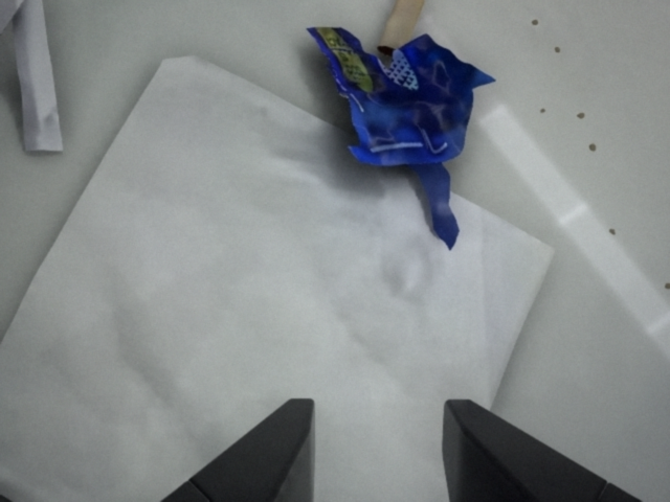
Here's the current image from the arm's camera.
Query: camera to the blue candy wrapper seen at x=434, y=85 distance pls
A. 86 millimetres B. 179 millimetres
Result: B
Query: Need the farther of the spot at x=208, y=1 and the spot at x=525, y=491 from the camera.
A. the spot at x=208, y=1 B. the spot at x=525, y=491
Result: A
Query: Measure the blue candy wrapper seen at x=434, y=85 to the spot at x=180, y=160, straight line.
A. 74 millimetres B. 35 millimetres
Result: A
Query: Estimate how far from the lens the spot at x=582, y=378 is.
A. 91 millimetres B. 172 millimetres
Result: B
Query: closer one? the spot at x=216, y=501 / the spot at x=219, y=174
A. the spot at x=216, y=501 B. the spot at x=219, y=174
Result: A
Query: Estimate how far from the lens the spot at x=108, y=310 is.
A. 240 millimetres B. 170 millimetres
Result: B
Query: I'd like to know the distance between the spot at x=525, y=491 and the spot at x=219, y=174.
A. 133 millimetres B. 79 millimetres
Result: A
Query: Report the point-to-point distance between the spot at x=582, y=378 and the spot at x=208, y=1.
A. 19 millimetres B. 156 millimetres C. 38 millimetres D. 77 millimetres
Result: B
